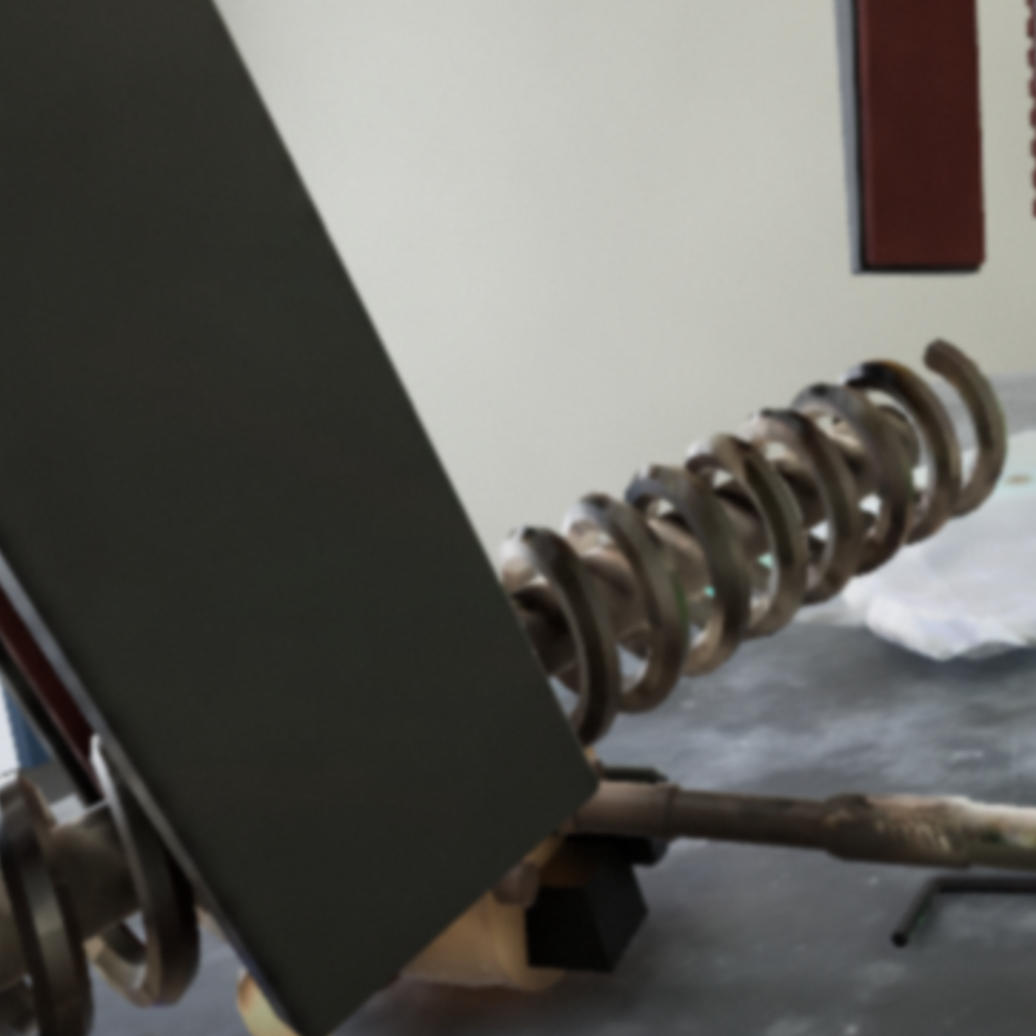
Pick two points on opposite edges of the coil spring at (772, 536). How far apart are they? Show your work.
Actual span ≈ 1.7 cm
Endpoints: (722, 434), (807, 607)
Span in the image = √((807 − 722)² + (607 − 434)²) = 193 px
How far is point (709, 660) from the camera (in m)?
0.107
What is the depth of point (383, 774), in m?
0.078
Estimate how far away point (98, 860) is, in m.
0.083
